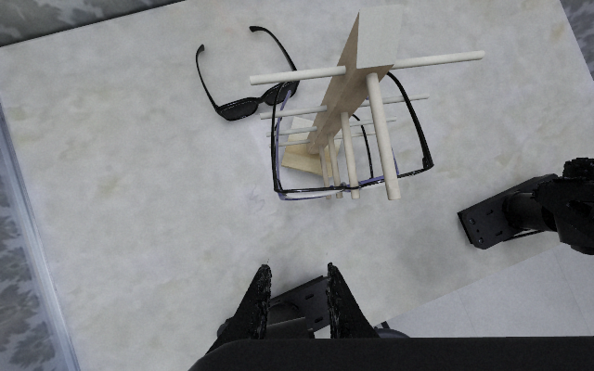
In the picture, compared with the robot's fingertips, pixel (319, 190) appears higher.
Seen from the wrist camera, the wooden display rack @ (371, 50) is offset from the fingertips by 4 cm to the right.
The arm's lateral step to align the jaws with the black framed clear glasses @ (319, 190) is 2 cm to the right.
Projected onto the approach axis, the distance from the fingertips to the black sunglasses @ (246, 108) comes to 31 cm.
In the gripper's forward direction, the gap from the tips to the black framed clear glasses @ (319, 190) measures 8 cm.
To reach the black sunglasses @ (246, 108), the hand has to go left.
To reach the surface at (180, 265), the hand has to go left.
